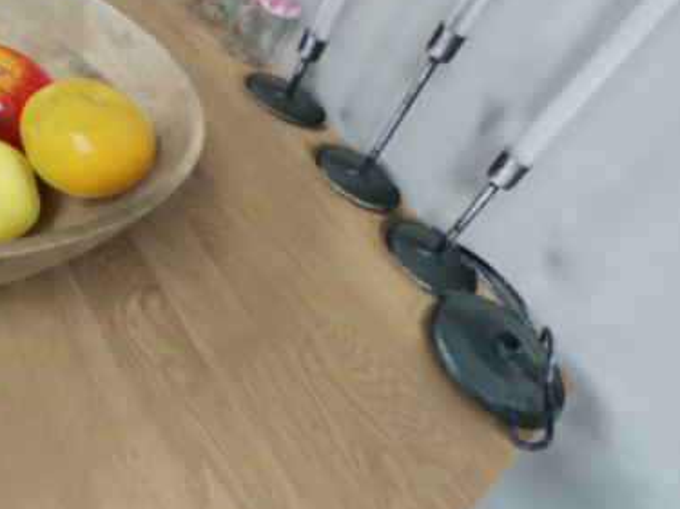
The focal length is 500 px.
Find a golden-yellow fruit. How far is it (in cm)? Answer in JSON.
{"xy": [69, 127], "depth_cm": 26.3}
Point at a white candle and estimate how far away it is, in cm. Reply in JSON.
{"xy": [610, 48], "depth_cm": 39.8}
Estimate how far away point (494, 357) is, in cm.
44.8
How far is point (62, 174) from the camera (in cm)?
26.9
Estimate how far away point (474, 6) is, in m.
0.477
